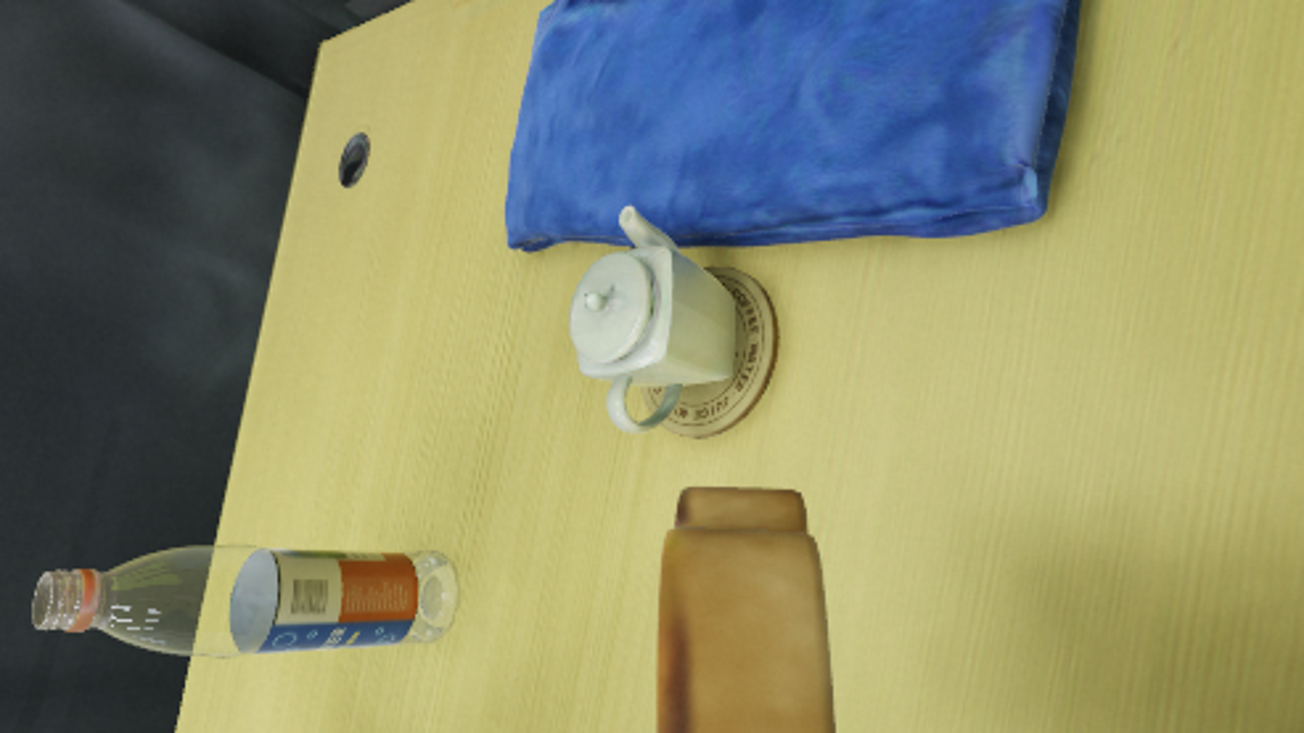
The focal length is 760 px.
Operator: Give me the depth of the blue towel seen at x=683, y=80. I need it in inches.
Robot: 16.4 inches
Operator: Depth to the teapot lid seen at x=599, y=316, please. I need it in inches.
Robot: 14.3 inches
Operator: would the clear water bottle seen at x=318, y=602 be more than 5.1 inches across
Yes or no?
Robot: No
